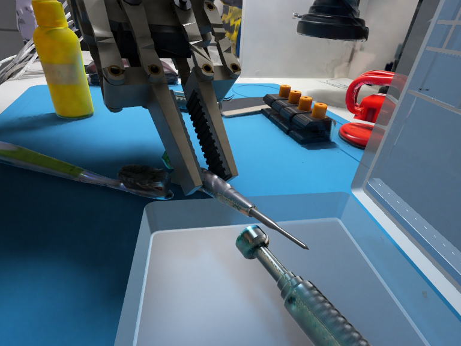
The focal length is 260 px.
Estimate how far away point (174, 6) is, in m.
0.149
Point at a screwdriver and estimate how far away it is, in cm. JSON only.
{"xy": [230, 195], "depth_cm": 12.3}
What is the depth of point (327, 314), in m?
0.091
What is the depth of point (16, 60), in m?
0.365
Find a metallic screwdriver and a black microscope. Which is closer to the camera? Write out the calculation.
Metallic screwdriver: at (308, 311), depth ≈ 9.3 cm
Black microscope: at (338, 25), depth ≈ 32.9 cm
Compare the depths: 9.3 < 32.9
Closer to the camera: metallic screwdriver
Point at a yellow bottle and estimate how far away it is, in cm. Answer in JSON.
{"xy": [76, 100], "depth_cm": 25.1}
